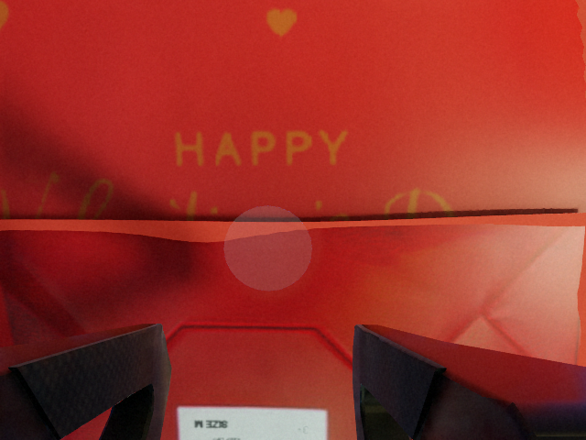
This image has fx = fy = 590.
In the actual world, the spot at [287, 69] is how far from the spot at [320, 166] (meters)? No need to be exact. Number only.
0.03
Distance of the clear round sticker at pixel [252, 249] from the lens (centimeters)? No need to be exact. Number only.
16
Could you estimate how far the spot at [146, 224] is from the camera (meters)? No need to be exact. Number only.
0.16
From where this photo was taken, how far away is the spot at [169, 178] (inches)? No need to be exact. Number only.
7
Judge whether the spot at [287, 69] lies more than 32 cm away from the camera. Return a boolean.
False
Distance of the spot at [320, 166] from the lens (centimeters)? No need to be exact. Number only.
16
